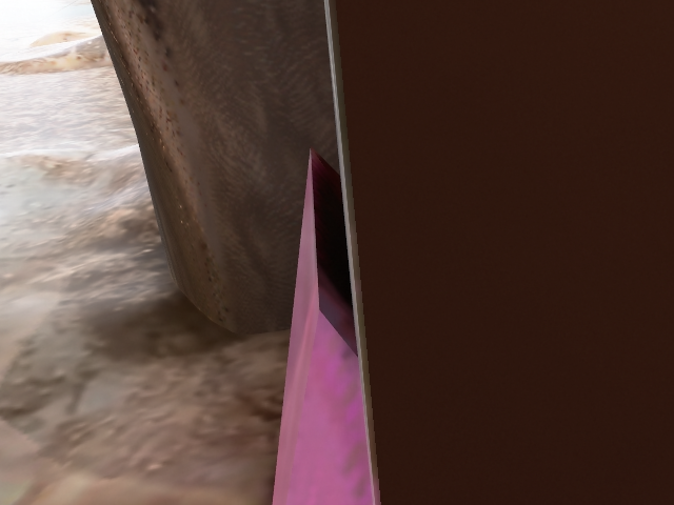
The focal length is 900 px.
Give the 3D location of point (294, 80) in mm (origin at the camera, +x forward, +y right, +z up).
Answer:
(473, -22, 91)

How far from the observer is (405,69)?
7.69 inches

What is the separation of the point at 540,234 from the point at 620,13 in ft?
0.170

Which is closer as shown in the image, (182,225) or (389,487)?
(389,487)

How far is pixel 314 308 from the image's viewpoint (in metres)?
0.297

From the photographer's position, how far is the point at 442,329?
0.703 ft

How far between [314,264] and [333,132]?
7.08 inches

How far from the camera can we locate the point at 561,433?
0.735ft

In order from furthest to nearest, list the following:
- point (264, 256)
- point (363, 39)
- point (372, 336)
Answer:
point (264, 256)
point (372, 336)
point (363, 39)

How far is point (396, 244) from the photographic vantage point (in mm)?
208

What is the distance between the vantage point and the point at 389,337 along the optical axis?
215 mm

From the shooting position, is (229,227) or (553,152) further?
(229,227)

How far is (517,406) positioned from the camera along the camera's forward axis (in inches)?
8.72

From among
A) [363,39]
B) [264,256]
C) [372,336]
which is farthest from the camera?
[264,256]

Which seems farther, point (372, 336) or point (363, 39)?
point (372, 336)

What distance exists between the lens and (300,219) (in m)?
0.503

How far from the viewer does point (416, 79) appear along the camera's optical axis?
0.643 ft

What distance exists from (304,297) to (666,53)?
6.69 inches

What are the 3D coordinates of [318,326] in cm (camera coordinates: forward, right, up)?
(28.4, -0.6, -2.4)

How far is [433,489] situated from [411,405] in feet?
0.081

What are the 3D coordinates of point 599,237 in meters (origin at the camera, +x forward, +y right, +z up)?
(0.208, 0.061, 0.004)

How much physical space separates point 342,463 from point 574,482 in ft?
0.259

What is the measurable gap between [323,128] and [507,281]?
0.934 ft
